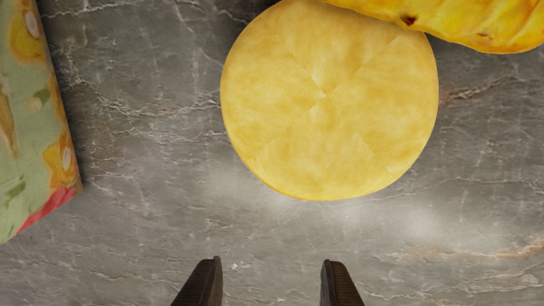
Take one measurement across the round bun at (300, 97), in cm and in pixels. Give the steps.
Physical size: about 9.1 cm
Endpoints: (221, 75), (430, 134)
Size in the image = sqrt((430 - 221)^2 + (134 - 75)^2) = 217 px
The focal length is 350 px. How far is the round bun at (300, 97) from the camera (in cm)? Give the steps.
Distance = focal length * physical size / size in the image = 350 * 9.1 / 217 = 14.7 cm
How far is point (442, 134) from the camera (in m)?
0.19
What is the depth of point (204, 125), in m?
0.21
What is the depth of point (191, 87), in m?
0.21
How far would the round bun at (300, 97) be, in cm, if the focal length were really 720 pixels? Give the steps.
Distance = focal length * physical size / size in the image = 720 * 9.1 / 217 = 30.2 cm
